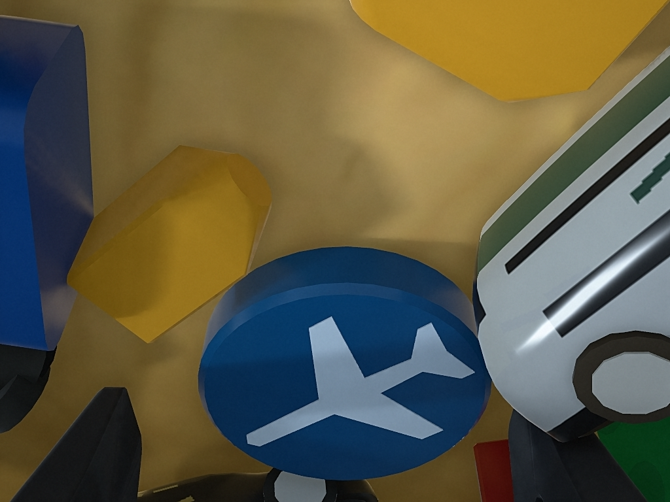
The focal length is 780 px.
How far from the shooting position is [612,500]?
0.077 meters

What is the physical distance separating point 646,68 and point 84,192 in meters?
0.063

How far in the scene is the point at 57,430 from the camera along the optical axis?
0.421ft

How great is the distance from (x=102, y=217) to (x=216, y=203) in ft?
0.064

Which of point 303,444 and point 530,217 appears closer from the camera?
point 530,217

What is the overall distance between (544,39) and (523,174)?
1.07 inches

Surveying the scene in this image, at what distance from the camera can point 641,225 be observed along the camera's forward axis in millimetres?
70

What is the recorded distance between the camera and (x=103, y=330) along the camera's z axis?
0.114 m

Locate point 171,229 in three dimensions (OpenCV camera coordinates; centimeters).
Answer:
(-1.8, -0.2, 8.3)

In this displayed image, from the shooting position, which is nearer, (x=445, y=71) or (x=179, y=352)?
(x=445, y=71)

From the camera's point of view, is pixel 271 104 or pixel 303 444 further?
pixel 303 444

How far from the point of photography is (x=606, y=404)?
7.7 centimetres

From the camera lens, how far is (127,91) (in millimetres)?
89

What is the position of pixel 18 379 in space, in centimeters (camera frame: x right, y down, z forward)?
(-4.2, 1.7, 10.4)

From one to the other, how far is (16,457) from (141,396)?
0.029 m

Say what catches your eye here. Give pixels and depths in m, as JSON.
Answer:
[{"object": "blue round disc", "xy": [362, 349], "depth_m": 0.100}, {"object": "small yellow toy brick", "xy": [147, 273], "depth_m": 0.087}]

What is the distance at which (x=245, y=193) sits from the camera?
0.084 meters

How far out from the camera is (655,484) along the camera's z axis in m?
0.095
